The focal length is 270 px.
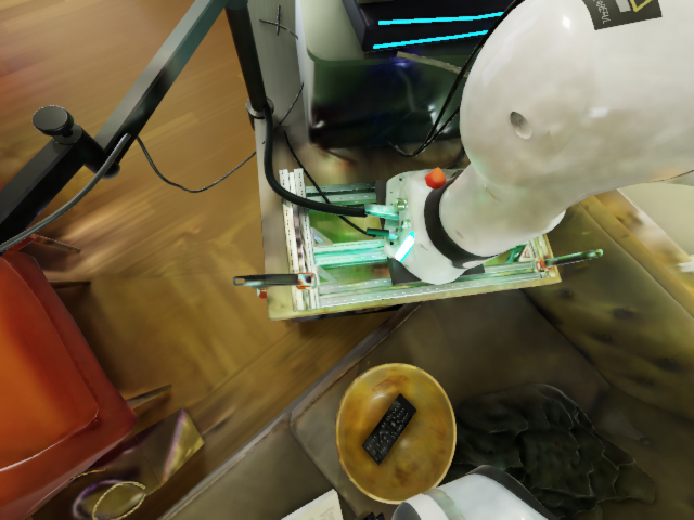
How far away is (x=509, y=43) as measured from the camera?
134 millimetres

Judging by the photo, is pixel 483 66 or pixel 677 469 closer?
pixel 483 66

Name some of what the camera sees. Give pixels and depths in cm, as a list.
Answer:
- paper bag (167,449): 85.7 cm
- black remote control (402,415): 68.8 cm
- wooden bowl (420,444): 67.3 cm

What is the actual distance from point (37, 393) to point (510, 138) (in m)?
1.046

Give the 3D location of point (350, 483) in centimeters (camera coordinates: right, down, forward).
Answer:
(1.0, 57.8, 69.3)

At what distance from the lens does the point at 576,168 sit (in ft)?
0.466

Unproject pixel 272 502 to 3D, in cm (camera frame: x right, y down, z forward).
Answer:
(-18.4, 59.9, 66.3)

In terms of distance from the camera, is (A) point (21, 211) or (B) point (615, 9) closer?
(B) point (615, 9)

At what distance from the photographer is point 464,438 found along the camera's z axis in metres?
0.660

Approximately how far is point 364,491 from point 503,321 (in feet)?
1.948

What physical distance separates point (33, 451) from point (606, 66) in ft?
3.623

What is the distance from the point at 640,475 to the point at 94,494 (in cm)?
139.6

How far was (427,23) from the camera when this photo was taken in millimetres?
365

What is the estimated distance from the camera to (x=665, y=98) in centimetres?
11.6

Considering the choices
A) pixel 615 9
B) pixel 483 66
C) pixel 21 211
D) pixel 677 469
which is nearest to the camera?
pixel 615 9

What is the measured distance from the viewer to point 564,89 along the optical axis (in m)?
0.119

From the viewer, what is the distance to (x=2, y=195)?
0.222 meters

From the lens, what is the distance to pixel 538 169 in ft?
0.473
